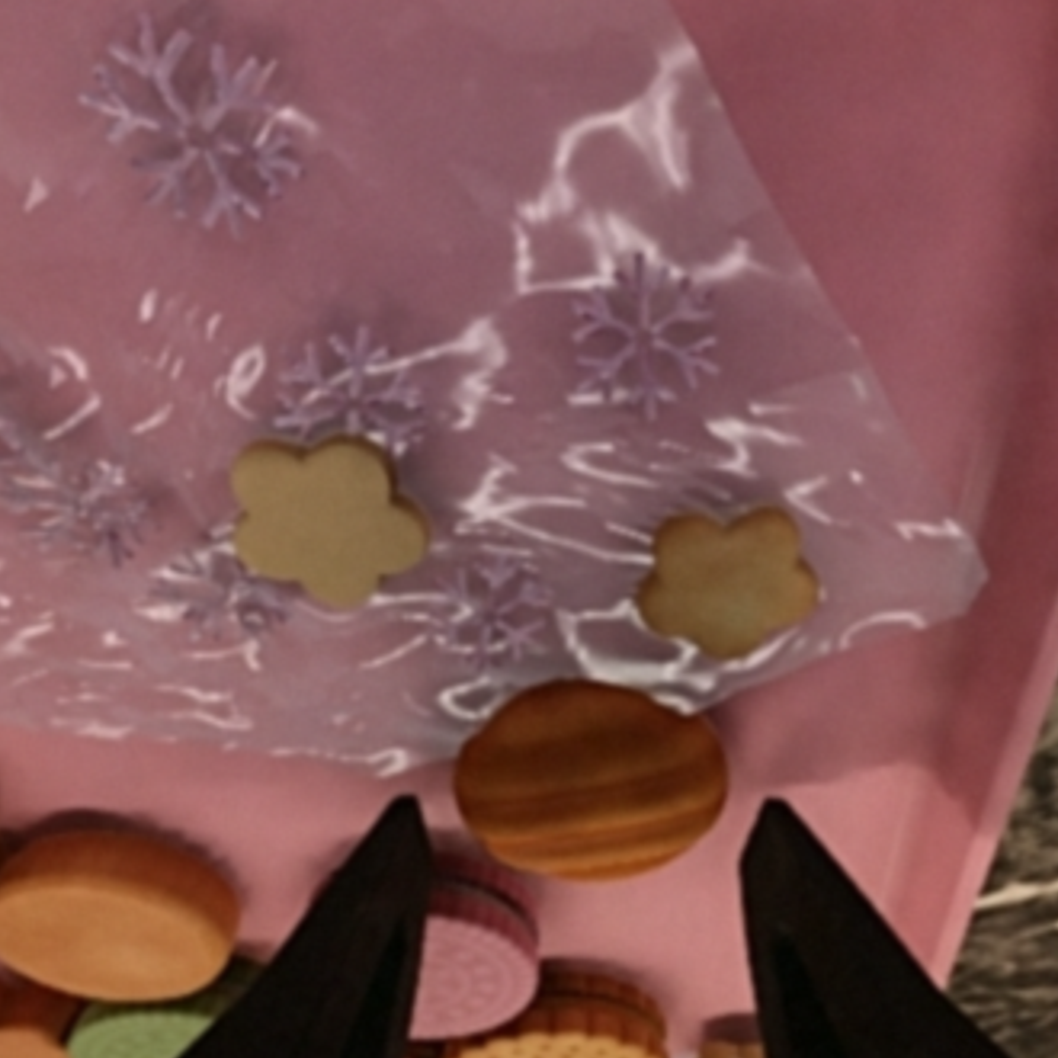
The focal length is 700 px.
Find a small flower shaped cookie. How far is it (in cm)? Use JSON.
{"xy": [700, 565], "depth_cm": 8.0}
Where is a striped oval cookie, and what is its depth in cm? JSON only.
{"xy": [559, 748], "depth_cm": 9.2}
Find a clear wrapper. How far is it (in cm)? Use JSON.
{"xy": [306, 280], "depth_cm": 6.4}
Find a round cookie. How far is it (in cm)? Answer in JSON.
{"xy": [56, 902], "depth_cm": 10.5}
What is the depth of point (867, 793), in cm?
11.1
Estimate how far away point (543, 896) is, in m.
0.123
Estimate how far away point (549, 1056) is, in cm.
13.1
